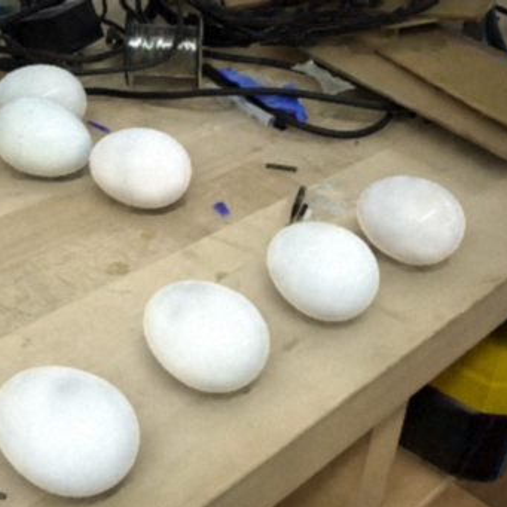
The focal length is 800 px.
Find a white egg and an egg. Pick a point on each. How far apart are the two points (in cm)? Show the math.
White egg: pixel (51, 137), depth ≈ 47.0 cm
Egg: pixel (321, 277), depth ≈ 36.9 cm
Gap across the image ≈ 17.0 cm
Depth gap = 47.0 - 36.9 = 10.1 cm
Straight-line distance = √(gap across the image² + depth gap²) = √(17.0² + 10.1²) = 19.8 cm
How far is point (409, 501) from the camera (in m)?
0.694
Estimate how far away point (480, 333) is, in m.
0.447
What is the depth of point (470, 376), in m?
0.640
